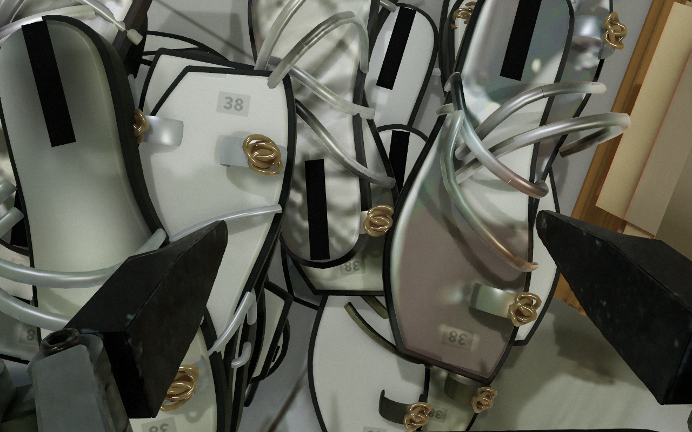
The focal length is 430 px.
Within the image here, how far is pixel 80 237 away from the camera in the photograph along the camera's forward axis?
8.45 inches

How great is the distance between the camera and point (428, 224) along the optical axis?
0.266 metres

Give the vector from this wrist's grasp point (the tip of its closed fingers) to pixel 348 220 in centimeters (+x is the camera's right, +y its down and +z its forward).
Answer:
(-0.9, 0.4, 13.5)

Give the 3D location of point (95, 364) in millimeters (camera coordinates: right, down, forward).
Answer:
(-37, 22, 64)

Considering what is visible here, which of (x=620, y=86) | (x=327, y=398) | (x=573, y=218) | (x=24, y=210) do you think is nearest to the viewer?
(x=573, y=218)

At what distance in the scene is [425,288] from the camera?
26.2 centimetres

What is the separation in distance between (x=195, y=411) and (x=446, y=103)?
22.6 centimetres

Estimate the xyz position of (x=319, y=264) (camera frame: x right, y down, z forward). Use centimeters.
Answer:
(-1.8, 3.2, 28.1)

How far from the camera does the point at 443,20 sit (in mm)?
331

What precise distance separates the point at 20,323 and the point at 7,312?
0.119 m

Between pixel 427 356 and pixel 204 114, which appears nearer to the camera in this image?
pixel 204 114

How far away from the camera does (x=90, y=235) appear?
0.215m

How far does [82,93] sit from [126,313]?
178mm

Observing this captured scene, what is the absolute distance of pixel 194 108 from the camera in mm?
236

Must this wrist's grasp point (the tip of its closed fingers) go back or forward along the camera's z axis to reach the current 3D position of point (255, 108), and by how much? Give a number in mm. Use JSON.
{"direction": "forward", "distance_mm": 99}

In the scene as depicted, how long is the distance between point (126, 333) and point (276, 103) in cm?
18.5

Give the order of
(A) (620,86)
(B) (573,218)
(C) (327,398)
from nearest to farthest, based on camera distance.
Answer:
(B) (573,218)
(C) (327,398)
(A) (620,86)

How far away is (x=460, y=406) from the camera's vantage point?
343mm

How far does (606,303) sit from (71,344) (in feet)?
0.338

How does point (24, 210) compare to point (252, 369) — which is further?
point (252, 369)

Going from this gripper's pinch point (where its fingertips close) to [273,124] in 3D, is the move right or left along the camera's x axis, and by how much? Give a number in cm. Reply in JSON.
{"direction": "left", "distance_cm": 5.1}

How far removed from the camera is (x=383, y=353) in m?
0.322

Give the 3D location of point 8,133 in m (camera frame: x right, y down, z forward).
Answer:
(-0.165, -0.041, 0.210)

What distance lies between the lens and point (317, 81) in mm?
260

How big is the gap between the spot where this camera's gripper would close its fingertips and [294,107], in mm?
128

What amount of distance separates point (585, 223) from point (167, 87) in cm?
22.9

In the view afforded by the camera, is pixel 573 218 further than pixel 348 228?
No
